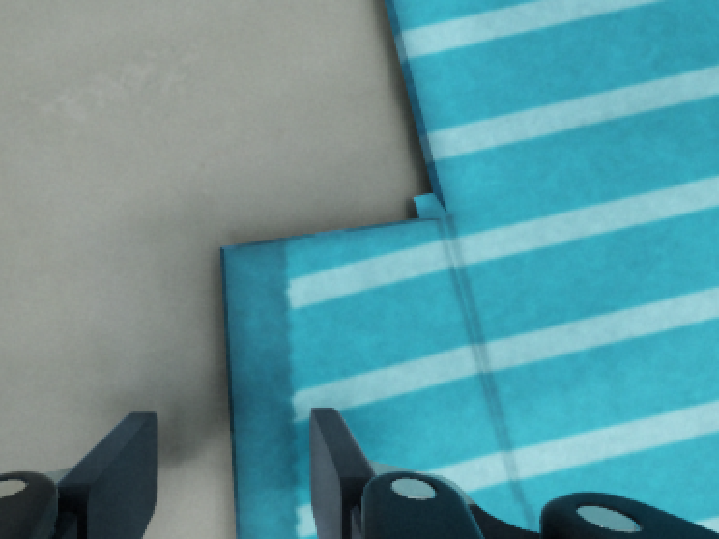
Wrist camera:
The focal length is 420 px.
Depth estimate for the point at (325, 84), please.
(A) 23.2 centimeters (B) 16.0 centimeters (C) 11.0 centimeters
(C) 11.0 centimeters
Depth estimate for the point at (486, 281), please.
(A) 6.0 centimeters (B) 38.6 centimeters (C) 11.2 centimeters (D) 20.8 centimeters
(C) 11.2 centimeters
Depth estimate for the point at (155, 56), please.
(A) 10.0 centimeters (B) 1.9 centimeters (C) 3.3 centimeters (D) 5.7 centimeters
(A) 10.0 centimeters
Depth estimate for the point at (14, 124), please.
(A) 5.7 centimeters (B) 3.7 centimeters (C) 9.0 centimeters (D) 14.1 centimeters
(C) 9.0 centimeters
